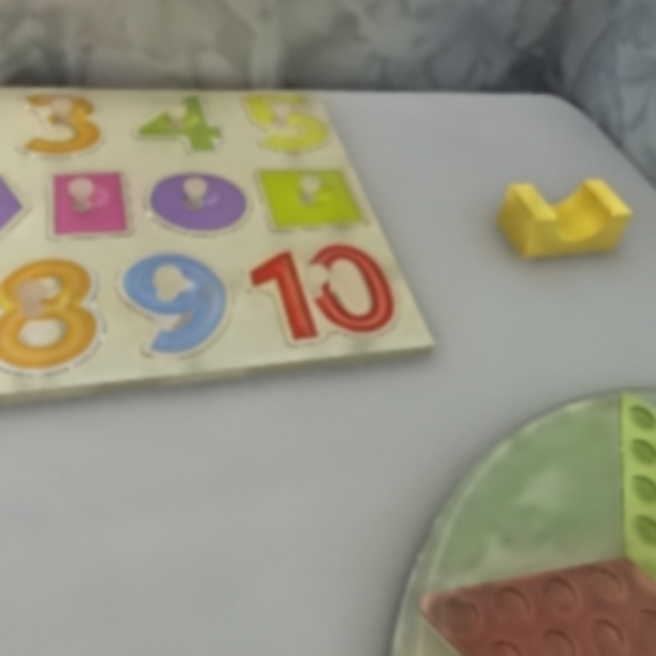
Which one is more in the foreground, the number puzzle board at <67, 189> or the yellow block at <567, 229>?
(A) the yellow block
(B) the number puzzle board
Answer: (B) the number puzzle board
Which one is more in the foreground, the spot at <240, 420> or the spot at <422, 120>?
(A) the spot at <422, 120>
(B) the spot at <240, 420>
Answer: (B) the spot at <240, 420>
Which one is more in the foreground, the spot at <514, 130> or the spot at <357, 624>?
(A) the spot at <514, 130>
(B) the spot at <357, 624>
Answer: (B) the spot at <357, 624>
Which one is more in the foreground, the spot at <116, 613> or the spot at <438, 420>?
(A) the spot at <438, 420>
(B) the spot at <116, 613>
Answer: (B) the spot at <116, 613>
